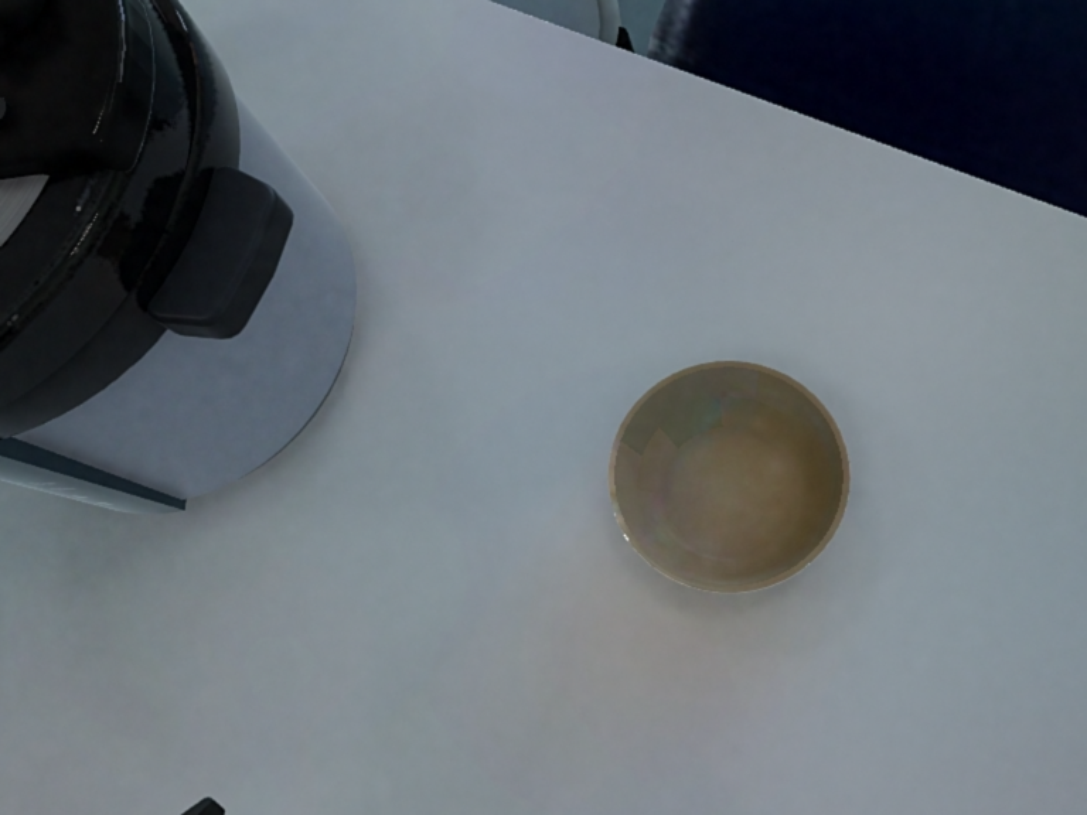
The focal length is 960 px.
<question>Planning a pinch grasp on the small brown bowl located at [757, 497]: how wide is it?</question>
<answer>Maybe 119 millimeters.</answer>
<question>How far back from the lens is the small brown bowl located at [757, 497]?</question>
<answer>It's roughly 510 millimeters from the lens.</answer>
